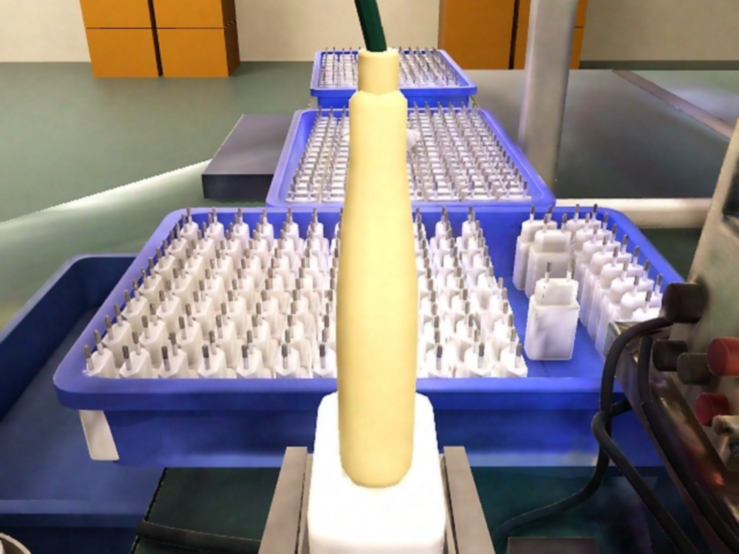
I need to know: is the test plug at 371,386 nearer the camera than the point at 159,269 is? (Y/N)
Y
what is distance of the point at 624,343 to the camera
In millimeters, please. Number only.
376
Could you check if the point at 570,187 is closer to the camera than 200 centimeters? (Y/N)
Y
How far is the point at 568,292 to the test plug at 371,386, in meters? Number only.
0.492
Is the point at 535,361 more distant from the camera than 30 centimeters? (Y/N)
Y
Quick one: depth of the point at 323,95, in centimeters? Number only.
126.3
